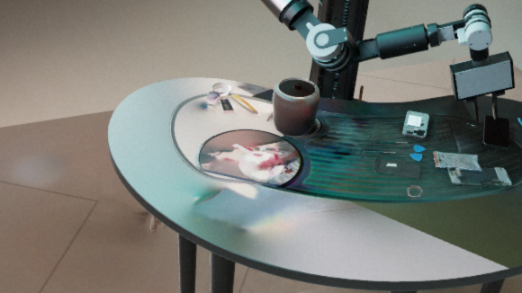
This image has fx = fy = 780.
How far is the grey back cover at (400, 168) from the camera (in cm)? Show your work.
Physical size ≈ 11.1 cm
Endpoints: (374, 164), (420, 172)
Size in pixels = √((420 − 374)² + (172 − 164)²) = 47 px
Distance from the camera = focal length × physical size / size in pixels = 780 × 11.1 / 47 = 184.2 cm
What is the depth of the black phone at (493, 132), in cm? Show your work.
Physical size ≈ 6.8 cm
Endpoints: (483, 132), (509, 132)
Size in pixels = 509 − 483 = 26 px
Distance from the camera = focal length × physical size / size in pixels = 780 × 6.8 / 26 = 204.0 cm
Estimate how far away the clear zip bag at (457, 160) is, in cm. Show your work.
Physical size ≈ 10.6 cm
Endpoints: (433, 158), (477, 162)
Size in pixels = √((477 − 433)² + (162 − 158)²) = 44 px
Distance from the camera = focal length × physical size / size in pixels = 780 × 10.6 / 44 = 187.9 cm
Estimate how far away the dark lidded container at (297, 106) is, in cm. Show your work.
Physical size ≈ 11.3 cm
Endpoints: (272, 106), (318, 106)
Size in pixels = 318 − 272 = 46 px
Distance from the camera = focal length × physical size / size in pixels = 780 × 11.3 / 46 = 191.6 cm
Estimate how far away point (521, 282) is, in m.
2.543
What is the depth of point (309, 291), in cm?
247.4
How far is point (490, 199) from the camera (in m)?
1.809
